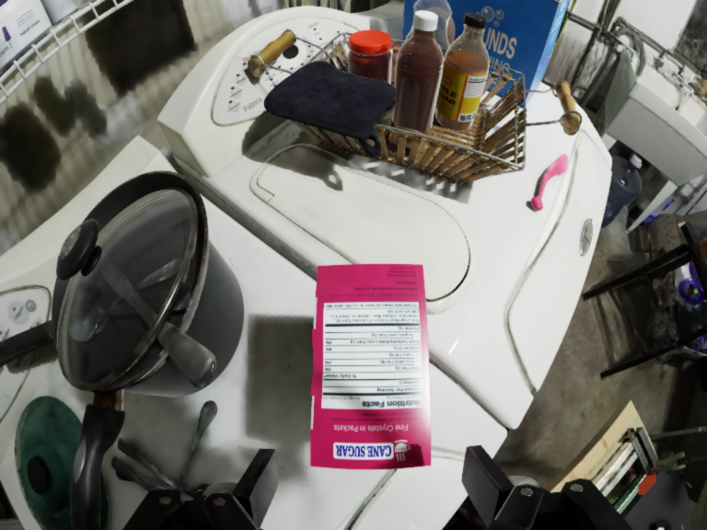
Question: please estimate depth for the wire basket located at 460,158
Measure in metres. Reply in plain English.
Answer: The camera depth at the wire basket located at 460,158 is 0.426 meters.

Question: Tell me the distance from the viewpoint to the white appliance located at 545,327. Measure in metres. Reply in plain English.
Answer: The white appliance located at 545,327 lies at roughly 0.369 meters from the camera.

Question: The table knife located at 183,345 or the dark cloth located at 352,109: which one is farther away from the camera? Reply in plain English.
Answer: Of the table knife located at 183,345 and the dark cloth located at 352,109, the camera is farther from the dark cloth.

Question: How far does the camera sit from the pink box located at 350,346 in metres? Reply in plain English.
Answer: The pink box located at 350,346 sits 0.173 meters from the camera.

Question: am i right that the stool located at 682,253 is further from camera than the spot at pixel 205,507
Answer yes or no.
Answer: yes

